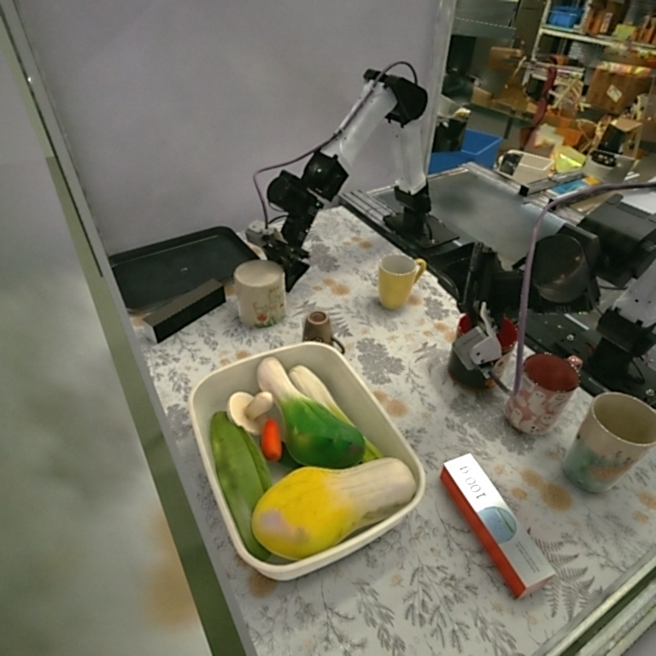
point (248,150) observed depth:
123 centimetres
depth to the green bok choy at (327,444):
64 centimetres
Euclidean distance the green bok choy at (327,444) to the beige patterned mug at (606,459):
40 centimetres
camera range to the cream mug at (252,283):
91 centimetres
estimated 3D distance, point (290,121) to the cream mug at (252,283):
58 centimetres
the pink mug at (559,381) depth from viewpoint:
77 centimetres
